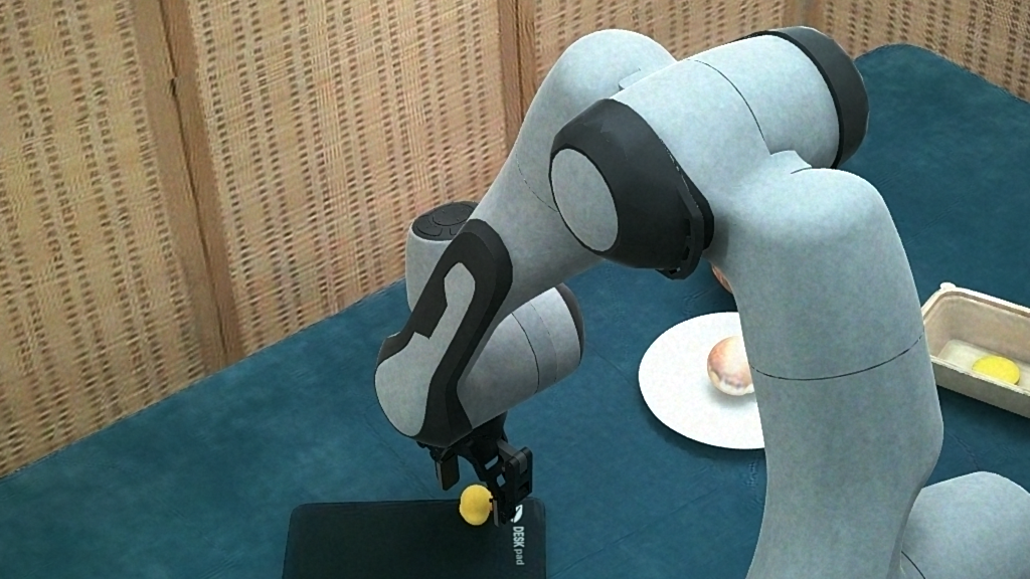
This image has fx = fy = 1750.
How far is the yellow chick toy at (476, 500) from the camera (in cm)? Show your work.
Physical size: about 3.8 cm
Edges: (476, 484), (476, 524)
Size in the image = 524 - 484 = 40 px
Depth = focal length * physical size / size in the image = 1750 * 3.8 / 40 = 166.2 cm
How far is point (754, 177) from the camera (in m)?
1.05
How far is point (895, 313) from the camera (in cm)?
103.3
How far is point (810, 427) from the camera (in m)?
1.05
